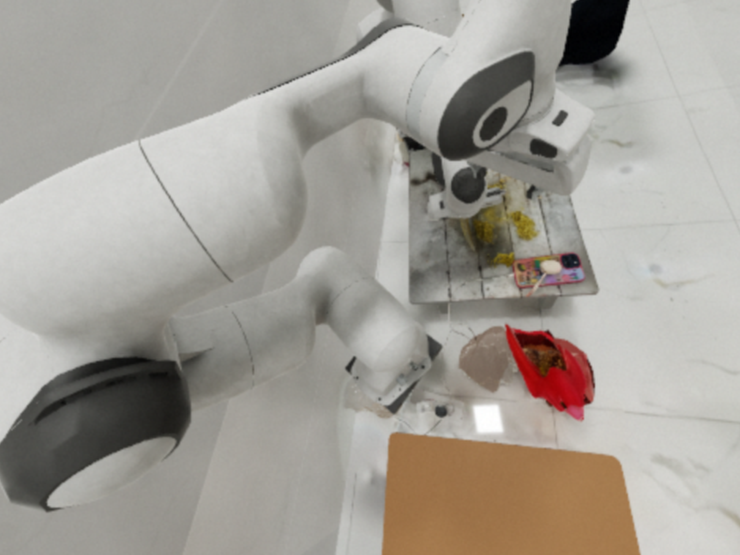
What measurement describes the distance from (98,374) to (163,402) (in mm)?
44

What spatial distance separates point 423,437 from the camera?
68.9 cm

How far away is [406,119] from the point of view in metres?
0.296

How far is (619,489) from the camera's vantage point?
1.796 ft

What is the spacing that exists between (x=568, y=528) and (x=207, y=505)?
2.063ft

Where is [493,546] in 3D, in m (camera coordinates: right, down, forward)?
(0.234, 0.496, 0.581)

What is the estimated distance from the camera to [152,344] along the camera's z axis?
232mm

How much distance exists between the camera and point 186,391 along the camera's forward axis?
0.252 meters

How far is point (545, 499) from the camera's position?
579mm

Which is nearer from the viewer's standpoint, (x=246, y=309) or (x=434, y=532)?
(x=246, y=309)

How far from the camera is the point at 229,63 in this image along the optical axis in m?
0.555

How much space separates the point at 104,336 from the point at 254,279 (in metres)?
0.430

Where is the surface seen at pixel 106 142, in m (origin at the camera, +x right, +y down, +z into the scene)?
(-0.318, -0.168, 0.384)

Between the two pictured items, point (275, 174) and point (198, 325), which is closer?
point (275, 174)

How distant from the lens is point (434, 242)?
0.910 m

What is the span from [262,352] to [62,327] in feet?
0.648

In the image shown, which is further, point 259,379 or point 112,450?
point 259,379
